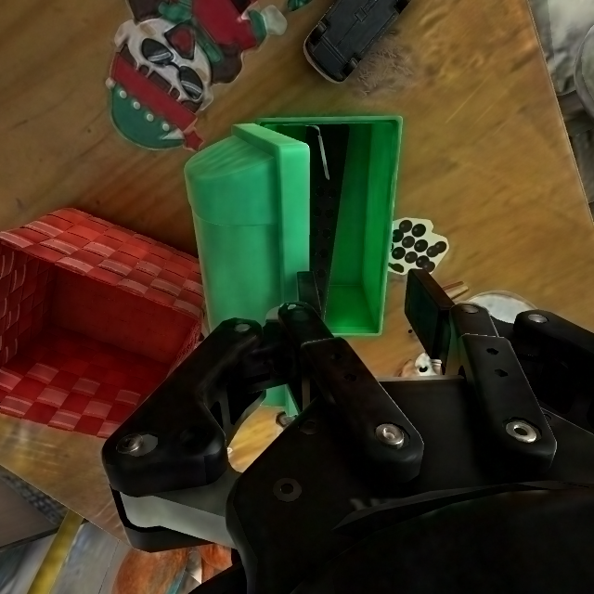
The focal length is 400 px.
The toy car near (334, 58) is the target. How far do I shift sideways and vertically to align? In millimetres, please.

Left: 3 millimetres / up: 96 millimetres

what's the in-plane offset to the spot at pixel (278, 21) from the tool tip's line
In millimetres, please.

Left: 35 millimetres / up: 117 millimetres

Along the tool's pointing axis, how far past the tip is the toy car near (334, 58)? In millimetres, please.

About 106 millimetres

